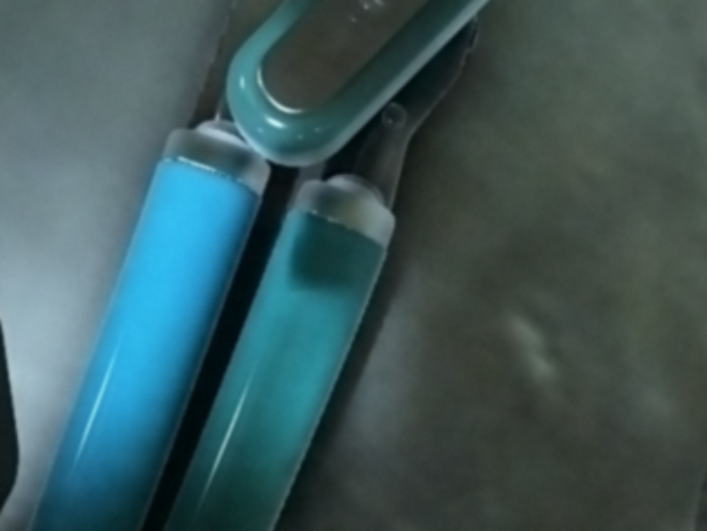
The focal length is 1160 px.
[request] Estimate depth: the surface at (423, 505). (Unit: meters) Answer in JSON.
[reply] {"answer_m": 0.25}
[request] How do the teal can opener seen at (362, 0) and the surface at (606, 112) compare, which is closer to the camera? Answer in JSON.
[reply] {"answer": "teal can opener seen at (362, 0)"}
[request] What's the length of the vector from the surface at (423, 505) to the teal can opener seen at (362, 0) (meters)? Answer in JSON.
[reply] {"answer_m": 0.11}
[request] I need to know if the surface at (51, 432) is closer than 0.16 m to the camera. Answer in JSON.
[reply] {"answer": false}
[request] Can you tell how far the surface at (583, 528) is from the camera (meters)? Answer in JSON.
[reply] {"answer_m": 0.25}
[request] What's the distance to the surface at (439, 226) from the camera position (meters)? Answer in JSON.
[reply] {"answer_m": 0.26}
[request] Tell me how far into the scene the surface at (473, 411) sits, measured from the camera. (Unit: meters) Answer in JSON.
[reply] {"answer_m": 0.26}
